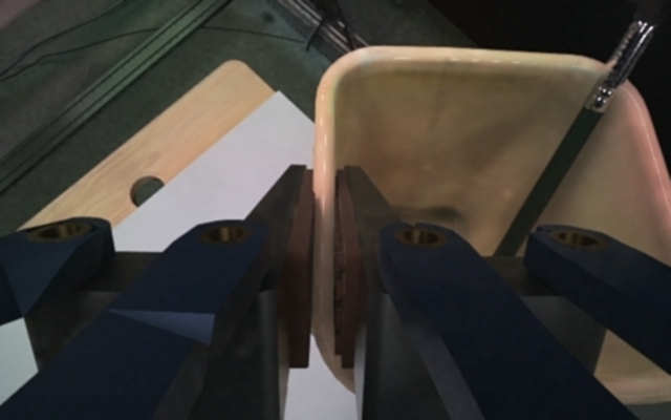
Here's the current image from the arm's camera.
Taking depth into account, the spot at pixel <477, 42> and the thin black brush at <558, 165> are 154.5 centimetres apart.
Checking the thin black brush at <558, 165> against the spot at pixel <519, 393>, the one with less depth is the spot at pixel <519, 393>.
Relative to the camera, the spot at pixel <329, 175> sits at a depth of 8.2 centimetres.
Seen from the camera, the spot at pixel <477, 42> lies at a depth of 144.2 centimetres.
